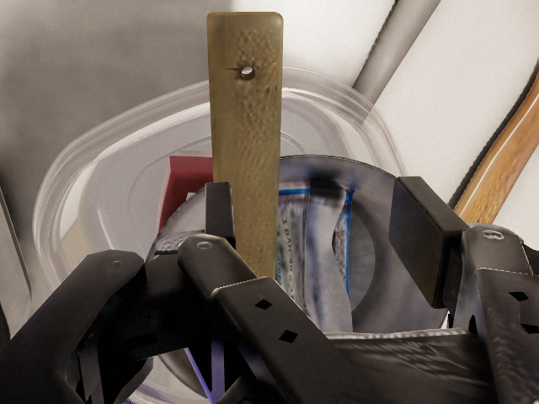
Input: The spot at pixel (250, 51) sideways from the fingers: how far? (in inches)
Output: left by 0.6 in
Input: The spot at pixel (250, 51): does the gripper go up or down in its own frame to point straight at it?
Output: up
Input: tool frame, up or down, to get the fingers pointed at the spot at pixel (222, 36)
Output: up
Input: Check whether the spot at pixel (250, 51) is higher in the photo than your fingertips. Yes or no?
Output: yes
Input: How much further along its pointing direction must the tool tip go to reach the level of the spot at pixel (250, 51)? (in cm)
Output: 3.7 cm
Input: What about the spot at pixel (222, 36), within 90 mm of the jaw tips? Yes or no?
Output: yes
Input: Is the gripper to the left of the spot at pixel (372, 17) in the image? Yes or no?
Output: yes
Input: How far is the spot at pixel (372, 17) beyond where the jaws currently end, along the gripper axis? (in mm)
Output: 117 mm
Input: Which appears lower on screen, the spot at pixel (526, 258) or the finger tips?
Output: the spot at pixel (526, 258)
